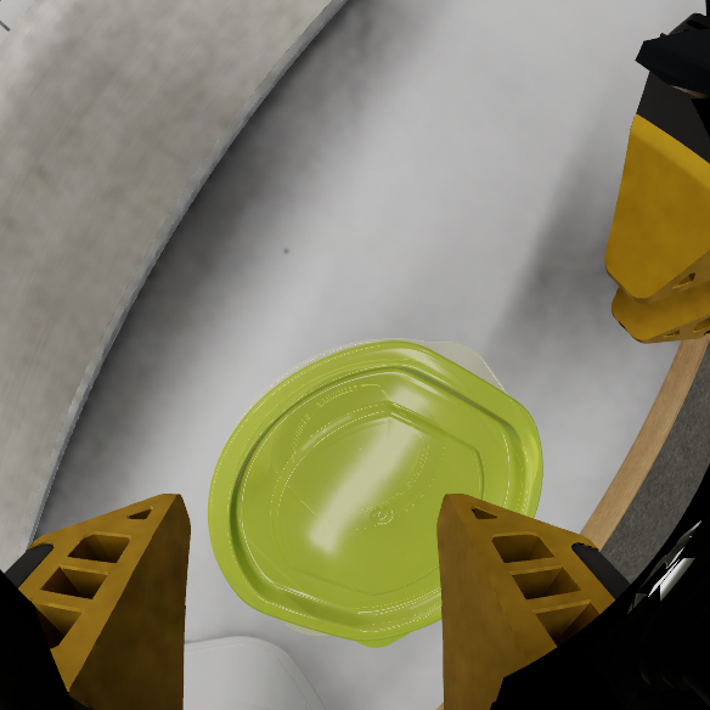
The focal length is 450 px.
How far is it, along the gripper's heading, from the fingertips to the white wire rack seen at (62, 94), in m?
0.130 metres from the fingertips.

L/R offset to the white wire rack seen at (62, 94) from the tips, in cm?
Should be 11.5 centimetres to the left.

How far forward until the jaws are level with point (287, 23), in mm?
Estimated 143 millimetres.

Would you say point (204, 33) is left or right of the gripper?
I'd say left.

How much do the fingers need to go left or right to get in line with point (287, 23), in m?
Something like 0.013 metres to the left.

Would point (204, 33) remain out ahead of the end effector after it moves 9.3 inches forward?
no

